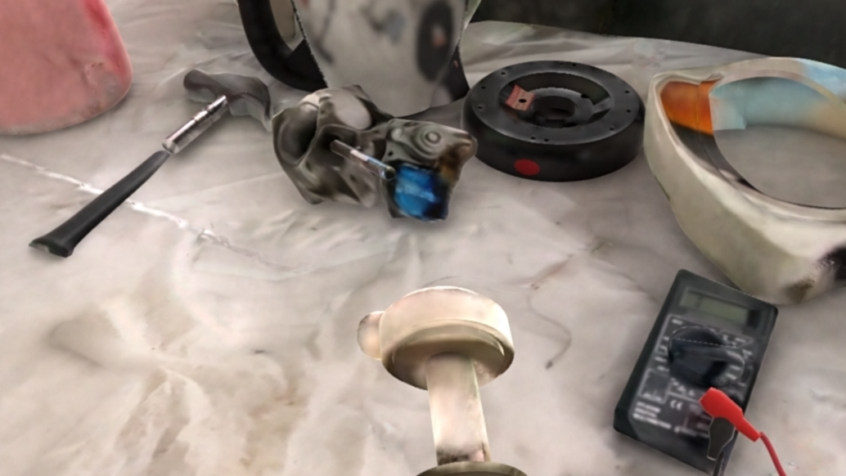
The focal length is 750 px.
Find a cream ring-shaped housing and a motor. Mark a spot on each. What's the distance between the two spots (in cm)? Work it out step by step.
Cream ring-shaped housing: pixel (785, 267), depth ≈ 49.7 cm
Motor: pixel (335, 142), depth ≈ 54.6 cm
Difference across the image ≈ 32.2 cm
Depth difference = 54.6 - 49.7 = 4.9 cm
Straight-line distance = √(difference across the image² + depth difference²) = √(32.2² + 4.9²) = 32.6 cm
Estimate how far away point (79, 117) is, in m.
0.675
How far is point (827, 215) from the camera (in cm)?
50.8
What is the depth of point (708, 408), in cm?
39.9
